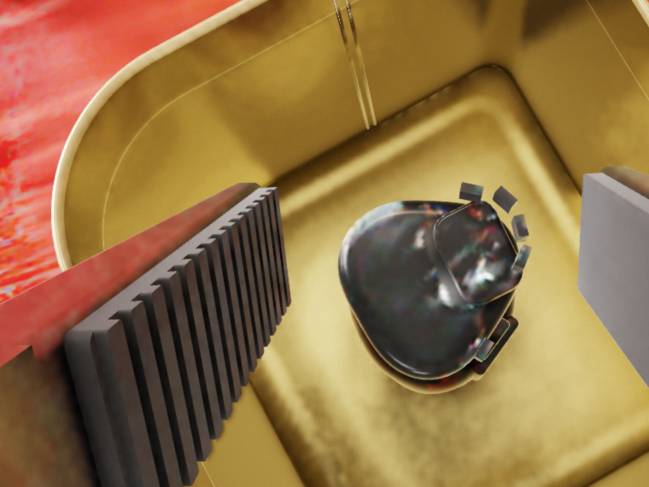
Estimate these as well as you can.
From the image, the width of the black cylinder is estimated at 3.8 centimeters.
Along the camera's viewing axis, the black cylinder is 13.5 centimeters out.
